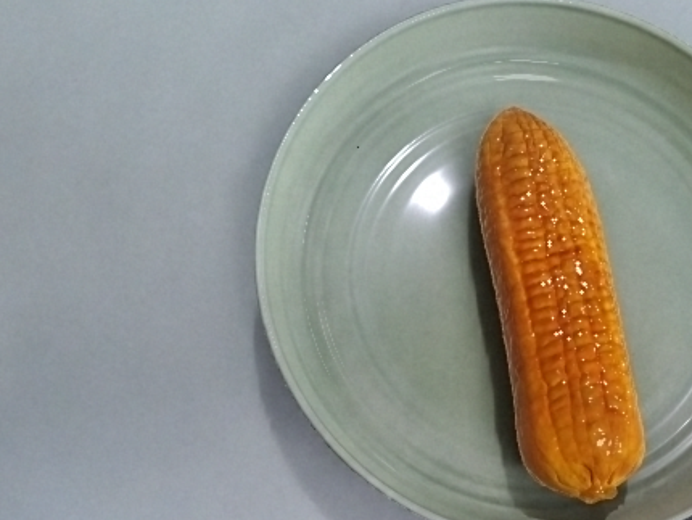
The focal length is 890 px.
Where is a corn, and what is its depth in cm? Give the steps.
Location: (578, 392)
Edge pixels: (514, 106), (593, 502)
Span in pixels = sqrt((593 - 514)^2 + (502 - 106)^2) = 404 px
Real span: about 13.4 cm
Distance = focal length * real span / span in pixels = 890 * 13.4 / 404 = 29.5 cm
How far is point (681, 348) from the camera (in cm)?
32.2
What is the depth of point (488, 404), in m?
0.309
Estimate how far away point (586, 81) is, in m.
0.335
